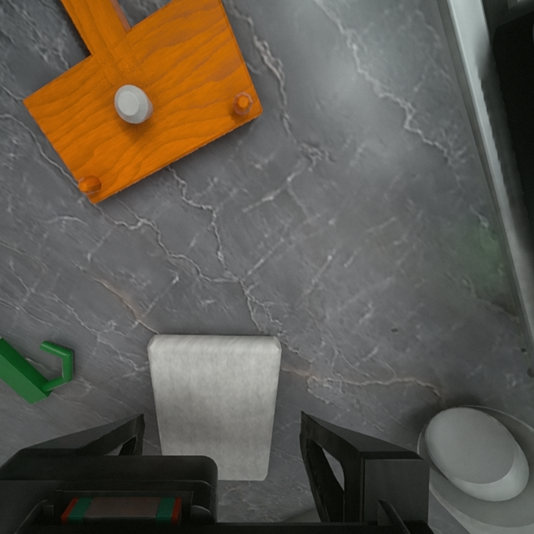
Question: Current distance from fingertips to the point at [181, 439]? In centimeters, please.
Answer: My estimate: 3.2 cm.

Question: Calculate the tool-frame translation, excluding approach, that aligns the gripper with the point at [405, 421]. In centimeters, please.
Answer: It's 12.2 cm to the right and 1.1 cm down in the gripper's frame.

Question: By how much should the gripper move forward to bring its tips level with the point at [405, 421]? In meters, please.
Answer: Approximately 0.022 m.

